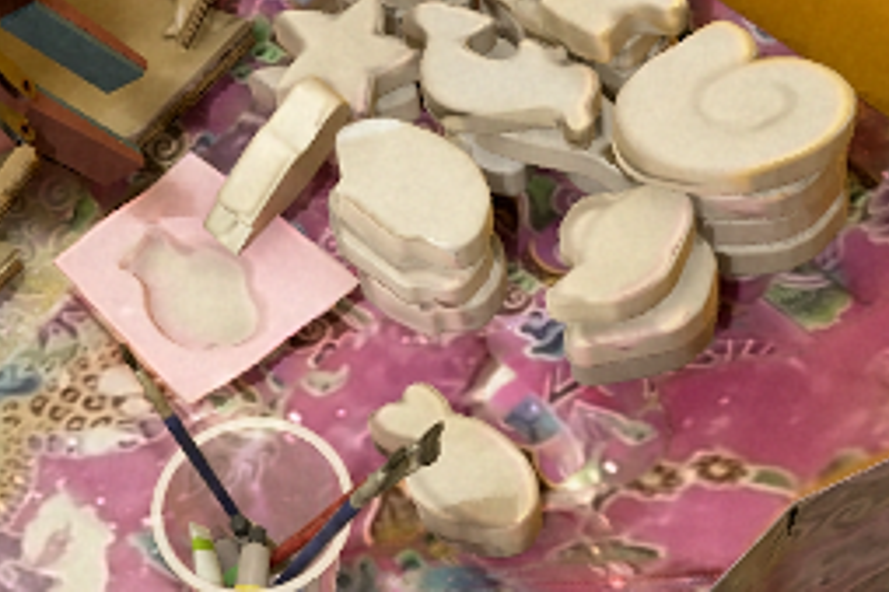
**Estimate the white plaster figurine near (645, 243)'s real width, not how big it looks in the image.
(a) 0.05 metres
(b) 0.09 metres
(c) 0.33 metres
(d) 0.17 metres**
a

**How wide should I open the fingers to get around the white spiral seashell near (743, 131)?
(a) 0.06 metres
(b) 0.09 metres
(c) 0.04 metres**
b

